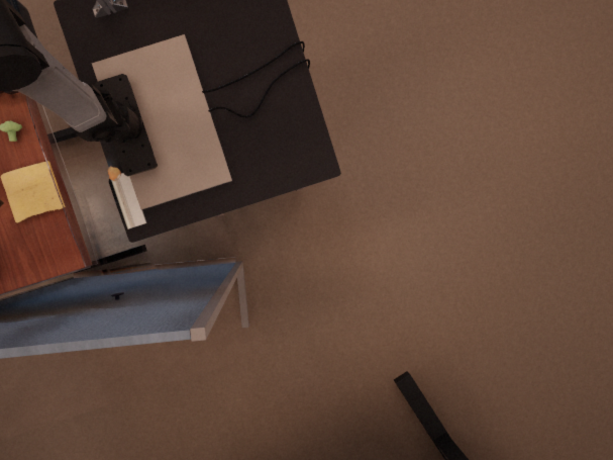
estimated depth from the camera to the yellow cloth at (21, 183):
0.7m.
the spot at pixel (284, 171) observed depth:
0.8m.
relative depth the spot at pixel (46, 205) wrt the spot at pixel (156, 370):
-0.7m.
